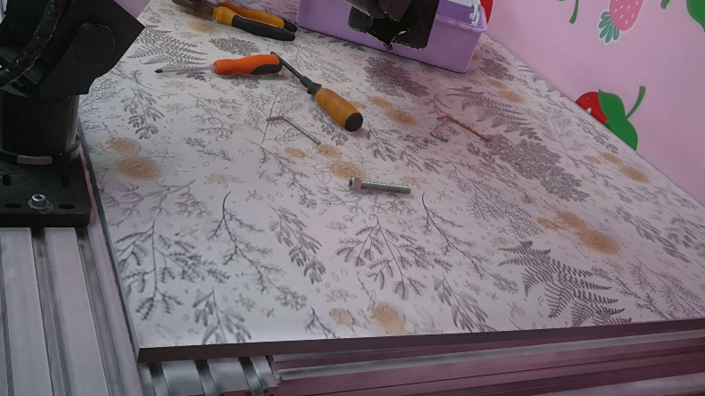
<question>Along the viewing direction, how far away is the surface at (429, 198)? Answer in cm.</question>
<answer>79.9 cm.</answer>
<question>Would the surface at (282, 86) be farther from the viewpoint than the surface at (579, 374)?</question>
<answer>Yes.</answer>
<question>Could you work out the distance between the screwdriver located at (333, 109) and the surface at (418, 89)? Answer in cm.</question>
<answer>20.4 cm.</answer>
